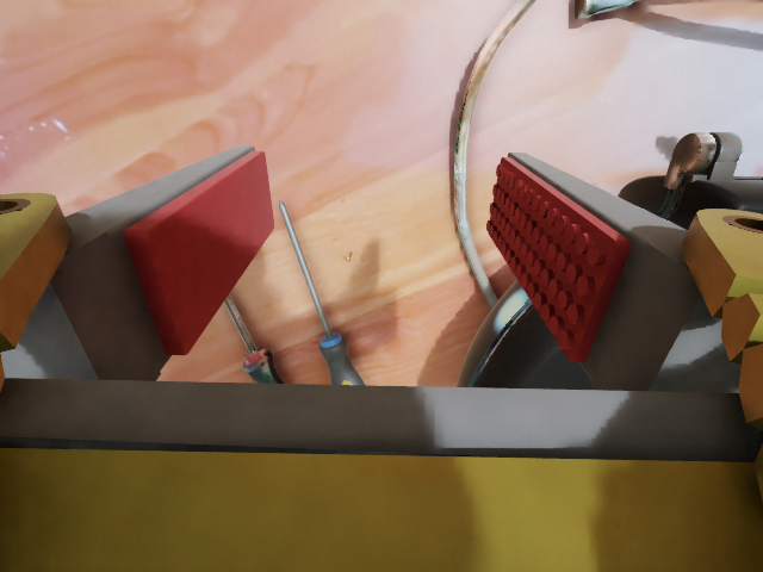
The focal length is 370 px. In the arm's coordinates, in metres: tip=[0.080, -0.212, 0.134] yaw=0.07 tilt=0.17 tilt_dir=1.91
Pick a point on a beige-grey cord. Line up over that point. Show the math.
Beige-grey cord: at (487, 290)
Spot straight below the gripper: (391, 165)
Offset right in the picture: about 0.068 m
Offset up in the picture: about -0.079 m
Picture right, in the arm's axes = (cos(yaw), sin(yaw)) = (cos(0.07), sin(0.07)) = (0.998, 0.070)
Picture up, in the arm's axes = (-sin(yaw), cos(yaw)) = (-0.070, 0.998)
Move = offset right * picture right + offset up * picture up = 0.068 * (0.998, 0.070) + (-0.079) * (-0.070, 0.998) = (0.073, -0.074) m
New position = tip + move = (0.080, -0.212) + (0.073, -0.074) = (0.153, -0.286) m
Distance to move = sqrt(0.073^2 + (-0.074)^2) = 0.104 m
Lined up before the move (within 0.02 m)? 0.104 >= 0.02, so no
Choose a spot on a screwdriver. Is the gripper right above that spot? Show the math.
Screwdriver: at (337, 347)
Spot straight below the gripper: (391, 165)
Offset right in the picture: about -0.034 m
Offset up in the picture: about -0.123 m
Picture right, in the arm's axes = (cos(yaw), sin(yaw)) = (cos(0.07), sin(0.07)) = (0.998, 0.070)
Picture up, in the arm's axes = (-sin(yaw), cos(yaw)) = (-0.070, 0.998)
Move = offset right * picture right + offset up * picture up = -0.034 * (0.998, 0.070) + (-0.123) * (-0.070, 0.998) = (-0.025, -0.125) m
New position = tip + move = (0.080, -0.212) + (-0.025, -0.125) = (0.055, -0.337) m
Distance to move = sqrt((-0.025)^2 + (-0.125)^2) = 0.127 m
Lined up (within 0.02 m)? 0.127 >= 0.02, so no
